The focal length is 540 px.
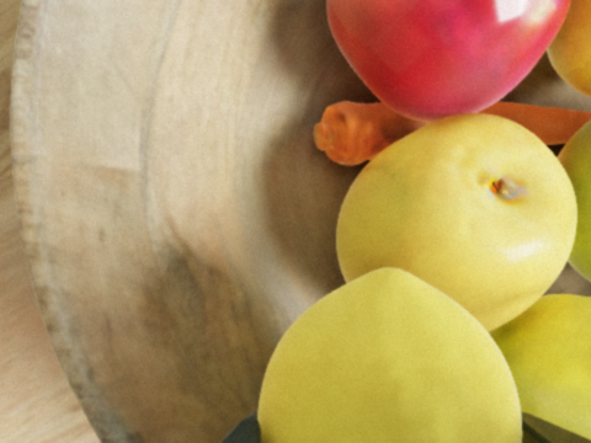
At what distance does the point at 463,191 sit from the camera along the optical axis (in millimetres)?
163

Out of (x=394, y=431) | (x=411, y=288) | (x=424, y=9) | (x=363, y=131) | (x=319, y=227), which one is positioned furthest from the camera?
(x=319, y=227)

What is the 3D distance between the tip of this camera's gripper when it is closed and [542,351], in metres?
0.07

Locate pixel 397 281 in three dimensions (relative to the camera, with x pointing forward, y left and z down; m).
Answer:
(0.135, -0.025, 0.015)

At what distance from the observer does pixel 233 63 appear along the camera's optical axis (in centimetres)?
20.4

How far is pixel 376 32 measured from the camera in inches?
6.77

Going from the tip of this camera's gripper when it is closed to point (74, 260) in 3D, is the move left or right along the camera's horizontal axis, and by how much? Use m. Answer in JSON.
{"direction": "left", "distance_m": 0.083}

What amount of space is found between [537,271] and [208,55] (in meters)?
0.13

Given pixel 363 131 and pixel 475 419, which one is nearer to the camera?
pixel 475 419

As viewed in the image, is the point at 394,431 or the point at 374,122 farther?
the point at 374,122

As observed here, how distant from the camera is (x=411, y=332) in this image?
0.12 metres

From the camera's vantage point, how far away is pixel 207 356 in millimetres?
180

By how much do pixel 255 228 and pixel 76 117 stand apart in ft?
0.28

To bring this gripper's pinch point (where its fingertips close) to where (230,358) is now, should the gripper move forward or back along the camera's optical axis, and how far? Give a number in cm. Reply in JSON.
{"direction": "forward", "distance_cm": 3.4}

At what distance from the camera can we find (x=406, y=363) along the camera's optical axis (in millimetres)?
117

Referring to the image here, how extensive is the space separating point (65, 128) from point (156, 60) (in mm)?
44

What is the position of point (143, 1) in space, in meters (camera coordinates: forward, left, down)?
(0.166, 0.047, -0.068)

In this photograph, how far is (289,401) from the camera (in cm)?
12.3

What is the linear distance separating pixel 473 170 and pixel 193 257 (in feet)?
0.32

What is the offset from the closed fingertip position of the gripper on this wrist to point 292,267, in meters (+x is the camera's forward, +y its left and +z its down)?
(0.069, 0.024, -0.041)

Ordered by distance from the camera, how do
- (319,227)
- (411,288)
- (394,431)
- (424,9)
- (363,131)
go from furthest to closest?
(319,227) → (363,131) → (424,9) → (411,288) → (394,431)

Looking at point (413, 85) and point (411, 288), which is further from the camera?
point (413, 85)

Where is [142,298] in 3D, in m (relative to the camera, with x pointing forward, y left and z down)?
(0.166, 0.048, 0.024)

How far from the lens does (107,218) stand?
0.16m

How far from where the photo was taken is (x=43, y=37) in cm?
13.8

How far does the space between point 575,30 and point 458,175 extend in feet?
0.24

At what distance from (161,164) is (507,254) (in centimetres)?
11.4
